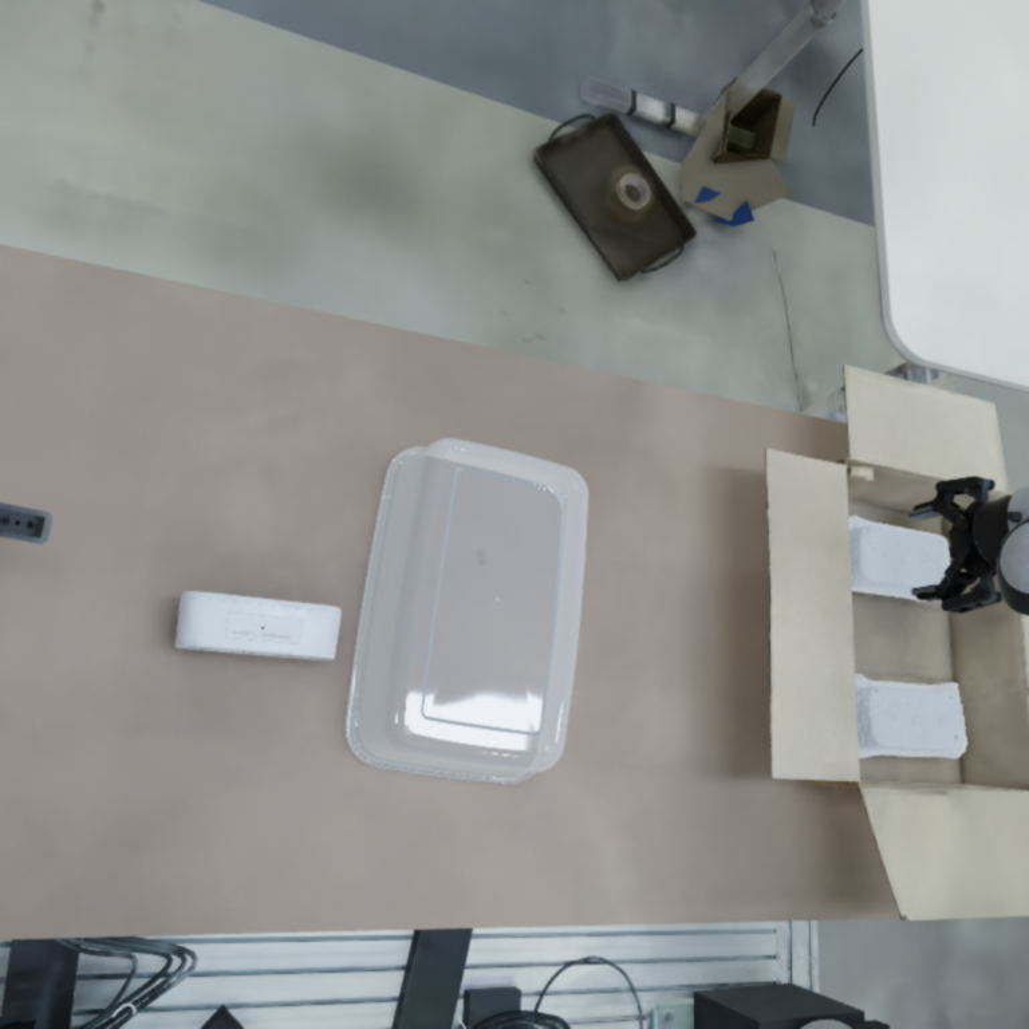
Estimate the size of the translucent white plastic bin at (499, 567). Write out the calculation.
Real size ≈ 31.4 cm
Edge pixels: (448, 776), (495, 447)
Size in the image = √((495 − 448)² + (776 − 447)²) = 332 px
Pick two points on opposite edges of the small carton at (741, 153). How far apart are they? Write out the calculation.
Real size ≈ 23.0 cm
Edge pixels: (700, 133), (781, 174)
Size in the image = √((781 − 700)² + (174 − 133)²) = 91 px
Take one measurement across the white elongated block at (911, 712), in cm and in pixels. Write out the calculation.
Real size ≈ 8.3 cm
Edge pixels: (911, 683), (911, 757)
Size in the image = 757 − 683 = 74 px
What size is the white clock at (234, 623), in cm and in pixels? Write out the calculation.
Real size ≈ 13.6 cm
Edge pixels: (178, 619), (338, 633)
Size in the image = √((338 − 178)² + (633 − 619)²) = 161 px
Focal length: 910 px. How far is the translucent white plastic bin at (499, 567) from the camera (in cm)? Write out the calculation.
Depth = focal length × real size / size in the image = 910 × 31.4 / 332 = 86.1 cm
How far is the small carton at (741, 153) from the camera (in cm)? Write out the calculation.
Depth = focal length × real size / size in the image = 910 × 23.0 / 91 = 230.0 cm
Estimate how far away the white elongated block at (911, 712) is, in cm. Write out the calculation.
Depth = focal length × real size / size in the image = 910 × 8.3 / 74 = 102.1 cm
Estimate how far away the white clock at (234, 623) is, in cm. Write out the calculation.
Depth = focal length × real size / size in the image = 910 × 13.6 / 161 = 76.9 cm
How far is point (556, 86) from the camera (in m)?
2.273
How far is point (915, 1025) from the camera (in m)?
2.076
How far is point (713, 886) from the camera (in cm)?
97.5
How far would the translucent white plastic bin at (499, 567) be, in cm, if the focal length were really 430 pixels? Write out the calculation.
Depth = focal length × real size / size in the image = 430 × 31.4 / 332 = 40.7 cm
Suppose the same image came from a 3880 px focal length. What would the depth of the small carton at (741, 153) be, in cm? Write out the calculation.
Depth = focal length × real size / size in the image = 3880 × 23.0 / 91 = 980.7 cm
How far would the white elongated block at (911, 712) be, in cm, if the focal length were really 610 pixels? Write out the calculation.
Depth = focal length × real size / size in the image = 610 × 8.3 / 74 = 68.4 cm
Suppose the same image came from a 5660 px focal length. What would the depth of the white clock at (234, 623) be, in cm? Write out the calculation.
Depth = focal length × real size / size in the image = 5660 × 13.6 / 161 = 478.1 cm
